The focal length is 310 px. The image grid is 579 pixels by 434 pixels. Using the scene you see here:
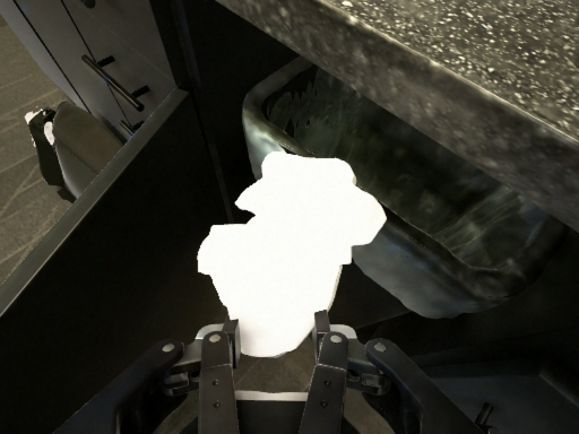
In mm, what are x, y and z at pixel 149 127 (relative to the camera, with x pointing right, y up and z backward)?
(-155, 100, -340)

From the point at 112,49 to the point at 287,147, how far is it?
1.090 feet

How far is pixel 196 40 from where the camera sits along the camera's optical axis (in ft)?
1.090

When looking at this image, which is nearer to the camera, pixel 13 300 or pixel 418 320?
pixel 13 300

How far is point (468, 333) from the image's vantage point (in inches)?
13.75

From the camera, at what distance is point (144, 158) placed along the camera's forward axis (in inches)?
13.16

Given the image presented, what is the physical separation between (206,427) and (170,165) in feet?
1.131

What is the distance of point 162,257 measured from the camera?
1.481 ft

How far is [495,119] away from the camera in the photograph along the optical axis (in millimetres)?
129

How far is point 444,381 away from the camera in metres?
0.380

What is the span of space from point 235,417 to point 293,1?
7.49 inches

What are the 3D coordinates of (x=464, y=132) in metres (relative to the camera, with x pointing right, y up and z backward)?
(0.081, 0.039, -0.142)

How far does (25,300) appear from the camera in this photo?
0.840 feet

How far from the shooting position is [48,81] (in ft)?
4.378

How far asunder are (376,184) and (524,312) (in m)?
0.565

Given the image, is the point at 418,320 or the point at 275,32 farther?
the point at 418,320

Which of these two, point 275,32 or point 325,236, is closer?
point 325,236
